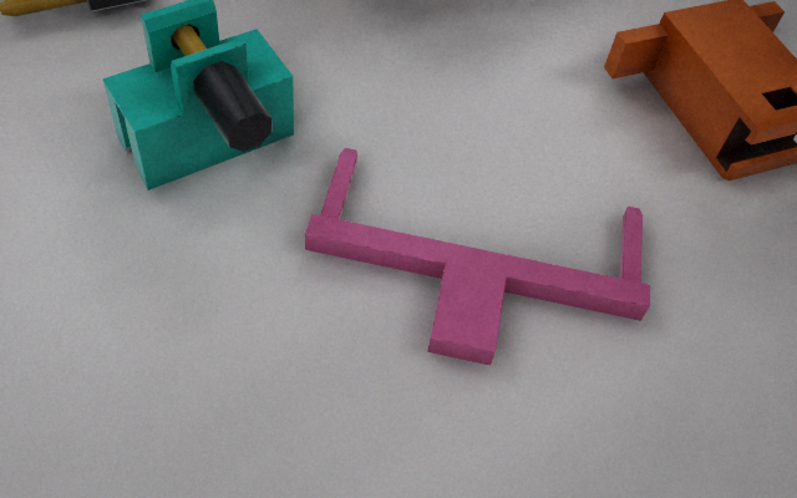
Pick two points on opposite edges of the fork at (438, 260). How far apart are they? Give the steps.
Actual span: about 12.4 cm
Edge pixels: (305, 233), (649, 304)
Apparent span = sqrt((649 - 305)^2 + (304 - 233)^2) = 351 px
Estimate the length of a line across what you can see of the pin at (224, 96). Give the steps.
Actual span: about 3.2 cm
Edge pixels: (204, 67), (259, 145)
Apparent span = sqrt((259 - 204)^2 + (145 - 67)^2) = 95 px
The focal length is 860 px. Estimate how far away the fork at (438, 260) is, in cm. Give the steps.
Distance = focal length * actual span / apparent span = 860 * 12.4 / 351 = 30.4 cm
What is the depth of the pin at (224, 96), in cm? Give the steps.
Distance = focal length * actual span / apparent span = 860 * 3.2 / 95 = 29.0 cm
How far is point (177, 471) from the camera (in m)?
0.263
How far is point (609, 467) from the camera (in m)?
0.276
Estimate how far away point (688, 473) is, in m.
0.277
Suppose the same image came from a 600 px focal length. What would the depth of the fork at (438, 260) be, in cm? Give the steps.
Distance = focal length * actual span / apparent span = 600 * 12.4 / 351 = 21.2 cm
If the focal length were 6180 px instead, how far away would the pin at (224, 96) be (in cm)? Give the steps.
Distance = focal length * actual span / apparent span = 6180 * 3.2 / 95 = 208.2 cm
